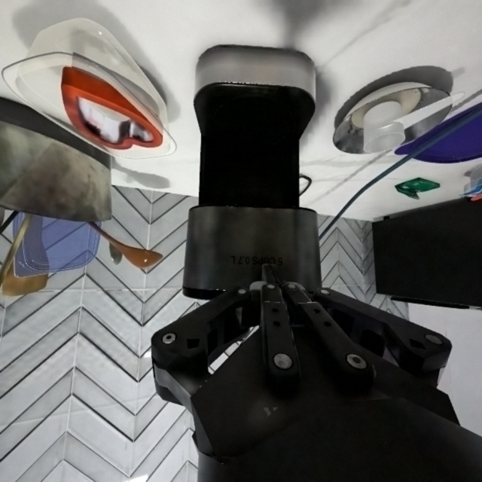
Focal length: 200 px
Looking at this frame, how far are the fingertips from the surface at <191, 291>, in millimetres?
Roughly 70 millimetres.
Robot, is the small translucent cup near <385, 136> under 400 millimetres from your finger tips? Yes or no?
yes
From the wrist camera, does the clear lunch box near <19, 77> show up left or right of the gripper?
Left!
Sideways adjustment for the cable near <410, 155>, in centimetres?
Probably 25.9 centimetres to the right.
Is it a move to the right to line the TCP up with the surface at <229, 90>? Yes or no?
no
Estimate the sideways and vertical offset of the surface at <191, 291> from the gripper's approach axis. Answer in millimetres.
You'd move 66 millimetres to the left and 20 millimetres down.
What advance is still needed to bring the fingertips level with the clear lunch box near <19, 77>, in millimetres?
Still 83 millimetres.
